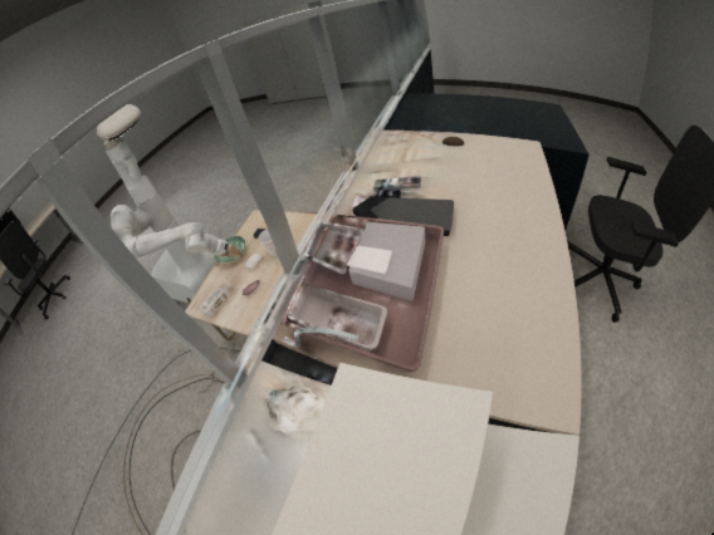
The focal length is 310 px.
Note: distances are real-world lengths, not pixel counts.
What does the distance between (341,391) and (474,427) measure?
0.237 meters

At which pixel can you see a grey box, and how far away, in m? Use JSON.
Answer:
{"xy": [404, 275], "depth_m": 0.829}

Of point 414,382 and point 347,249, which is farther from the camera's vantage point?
point 347,249

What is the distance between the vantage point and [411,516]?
1.183 ft

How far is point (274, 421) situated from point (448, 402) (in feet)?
1.412

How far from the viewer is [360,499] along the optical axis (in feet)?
1.286

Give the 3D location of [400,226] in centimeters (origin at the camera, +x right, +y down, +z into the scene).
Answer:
(13.4, -12.6, 95.4)

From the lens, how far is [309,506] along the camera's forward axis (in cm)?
39.2

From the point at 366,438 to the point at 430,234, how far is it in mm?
680

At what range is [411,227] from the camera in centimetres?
94.2

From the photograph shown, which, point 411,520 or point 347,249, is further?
point 347,249

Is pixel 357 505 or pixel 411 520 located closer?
pixel 411 520

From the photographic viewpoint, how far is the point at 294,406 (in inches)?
26.72

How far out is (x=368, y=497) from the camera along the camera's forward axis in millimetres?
392

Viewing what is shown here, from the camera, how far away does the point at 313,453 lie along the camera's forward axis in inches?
17.80

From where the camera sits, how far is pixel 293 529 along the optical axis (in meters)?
0.367

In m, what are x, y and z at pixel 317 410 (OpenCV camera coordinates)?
(-0.092, 0.337, 0.680)

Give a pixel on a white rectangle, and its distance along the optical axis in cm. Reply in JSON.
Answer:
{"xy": [370, 260], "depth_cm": 87.7}

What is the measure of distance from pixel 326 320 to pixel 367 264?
195 millimetres
